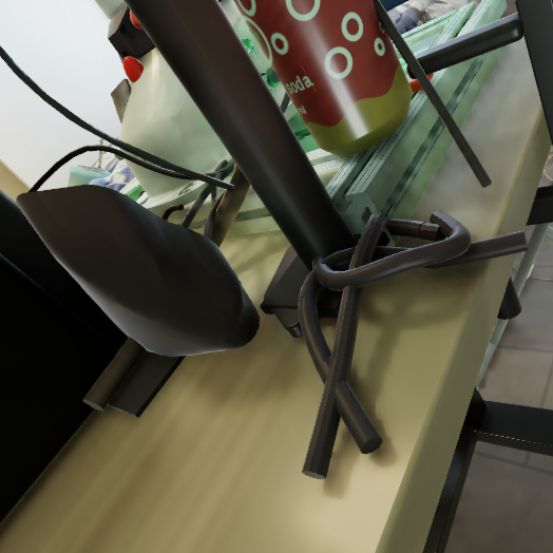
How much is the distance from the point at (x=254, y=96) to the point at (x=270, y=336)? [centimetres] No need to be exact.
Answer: 12 cm
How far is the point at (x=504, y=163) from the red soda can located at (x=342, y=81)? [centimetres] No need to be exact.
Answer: 10 cm
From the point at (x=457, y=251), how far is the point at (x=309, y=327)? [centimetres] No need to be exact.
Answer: 7 cm
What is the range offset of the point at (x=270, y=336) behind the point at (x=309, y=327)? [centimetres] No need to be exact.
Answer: 5 cm
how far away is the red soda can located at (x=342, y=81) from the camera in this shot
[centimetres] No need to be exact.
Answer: 23 cm
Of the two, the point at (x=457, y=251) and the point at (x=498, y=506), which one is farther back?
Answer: the point at (x=498, y=506)
